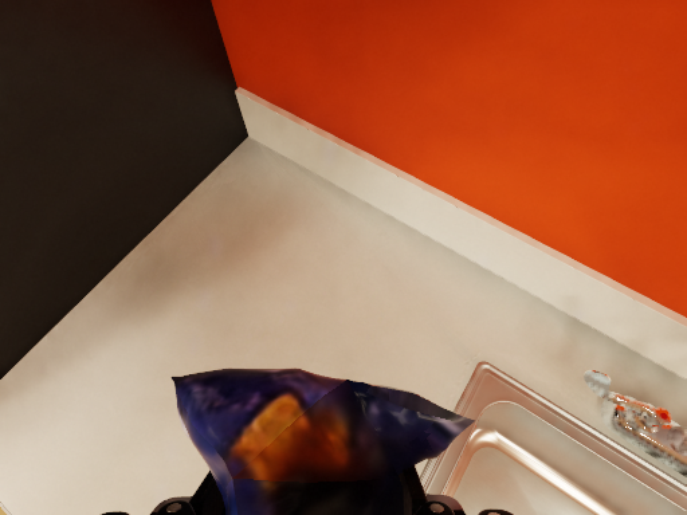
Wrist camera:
Is the distance from the camera to the blue snack bag near <352, 437> smaller than the distance from the camera to the surface at <393, 122>?
Answer:
yes
Please tell me the depth of the surface at <136, 289> as seen from the camera. In centimeters, please. Roughly is fine. Use a full sentence.
Answer:
Seen from the camera, the surface at <136, 289> lies at a depth of 57 centimeters.
Which is closest to the camera between the surface at <428, 441> and the surface at <679, 196>? Use a full sentence.
Answer:
Comparing the surface at <428, 441> and the surface at <679, 196>, the smaller distance from the camera belongs to the surface at <428, 441>.
How far is the surface at <63, 390> from me, looking through this camera? In centimeters, please. Roughly is fine. Use a full sentence.
Answer:
In camera coordinates, the surface at <63, 390> has a depth of 51 centimeters.
Roughly how far is the surface at <136, 289> from the blue snack bag near <352, 437> in the actual scene? In centimeters, please. Roughly is fine. Use a full sentence.
Answer:
A straight line from the surface at <136, 289> to the blue snack bag near <352, 437> would be 52 centimeters long.
Estimate the camera's range to the surface at <659, 130>. In centimeters, please. Roughly is fine. Use a full sentence.
Answer:
The surface at <659, 130> sits 31 centimeters from the camera.
Tell me the distance from the camera to the surface at <19, 99>. In centimeters, please. Roughly is fine. Use a full sentence.
Answer:
The range from the camera to the surface at <19, 99> is 37 centimeters.
